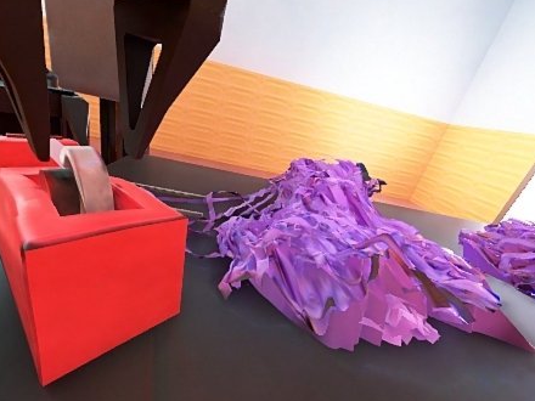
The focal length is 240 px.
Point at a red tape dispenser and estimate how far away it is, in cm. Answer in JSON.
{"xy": [67, 315], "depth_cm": 9.0}
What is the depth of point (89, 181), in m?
0.11
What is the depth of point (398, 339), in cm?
15.1
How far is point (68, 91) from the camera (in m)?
0.23
